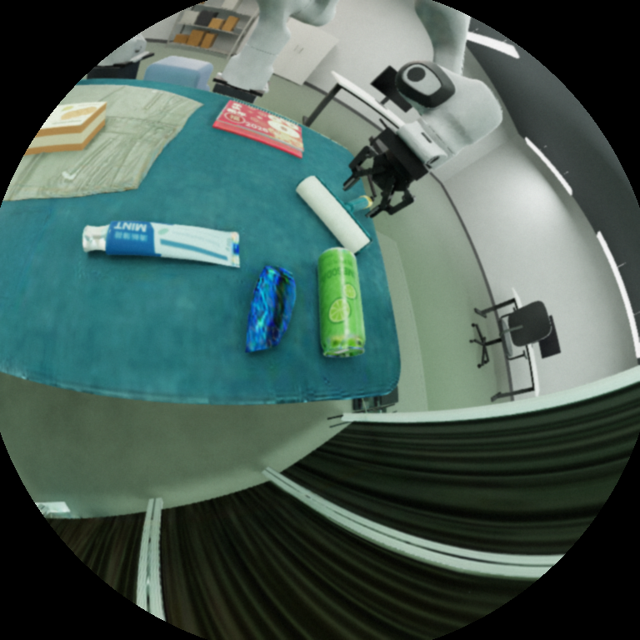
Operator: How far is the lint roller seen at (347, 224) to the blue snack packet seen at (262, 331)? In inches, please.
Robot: 9.4
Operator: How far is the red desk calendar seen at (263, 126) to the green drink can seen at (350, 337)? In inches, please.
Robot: 20.0
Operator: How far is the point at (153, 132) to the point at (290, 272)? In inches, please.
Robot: 14.7
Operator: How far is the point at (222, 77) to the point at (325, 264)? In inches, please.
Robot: 28.8
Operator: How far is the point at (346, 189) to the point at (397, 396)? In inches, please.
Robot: 53.3
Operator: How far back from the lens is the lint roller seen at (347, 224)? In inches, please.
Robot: 14.7
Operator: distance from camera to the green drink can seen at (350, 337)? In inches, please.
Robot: 10.7
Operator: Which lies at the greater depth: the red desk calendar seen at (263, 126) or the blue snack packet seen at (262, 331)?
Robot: red desk calendar
